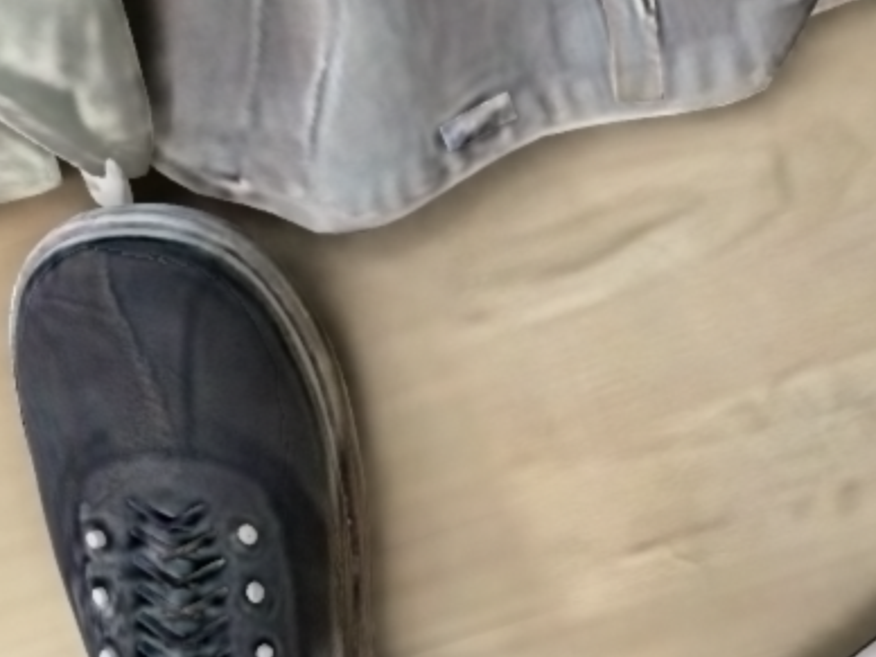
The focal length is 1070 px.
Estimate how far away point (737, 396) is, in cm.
31.7
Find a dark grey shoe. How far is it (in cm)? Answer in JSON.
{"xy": [220, 540], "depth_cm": 26.8}
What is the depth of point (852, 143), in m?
0.286
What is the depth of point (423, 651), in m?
0.354
